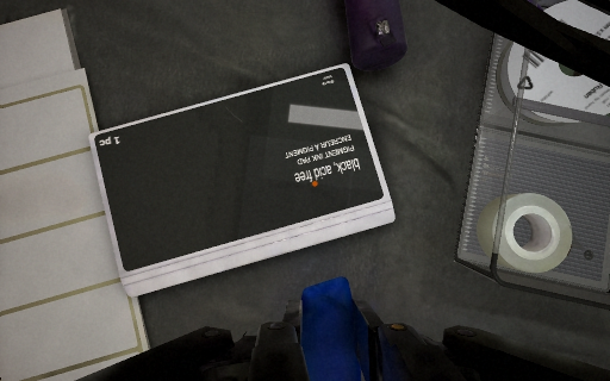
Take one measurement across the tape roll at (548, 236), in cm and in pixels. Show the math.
Actual size: about 5.1 cm
Edges: (537, 272), (549, 198)
Size in pixels = sqrt((549 - 537)^2 + (272 - 198)^2) = 75 px
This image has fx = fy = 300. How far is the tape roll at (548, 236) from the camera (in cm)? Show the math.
Distance = focal length * actual size / size in pixels = 300 * 5.1 / 75 = 20.4 cm
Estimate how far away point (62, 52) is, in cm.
23.2
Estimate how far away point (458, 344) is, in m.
0.081
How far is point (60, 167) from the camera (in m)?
0.222
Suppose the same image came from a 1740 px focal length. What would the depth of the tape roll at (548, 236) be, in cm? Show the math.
Distance = focal length * actual size / size in pixels = 1740 * 5.1 / 75 = 118.3 cm
